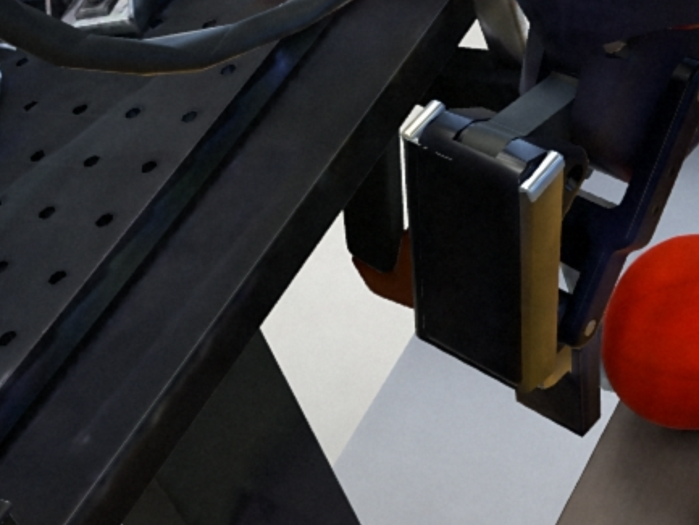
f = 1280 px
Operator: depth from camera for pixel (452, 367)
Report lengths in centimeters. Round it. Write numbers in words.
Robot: One hundred thirty-nine centimetres.
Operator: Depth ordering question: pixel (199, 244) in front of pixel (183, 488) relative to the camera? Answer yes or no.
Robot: Yes.
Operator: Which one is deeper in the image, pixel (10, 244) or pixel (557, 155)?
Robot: Pixel (10, 244).
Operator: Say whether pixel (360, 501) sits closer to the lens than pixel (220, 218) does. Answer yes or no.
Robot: No.
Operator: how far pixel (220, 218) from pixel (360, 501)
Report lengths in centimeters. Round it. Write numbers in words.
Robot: Ninety-four centimetres.
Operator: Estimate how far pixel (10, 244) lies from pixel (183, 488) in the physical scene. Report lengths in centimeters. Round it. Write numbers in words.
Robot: Twelve centimetres.
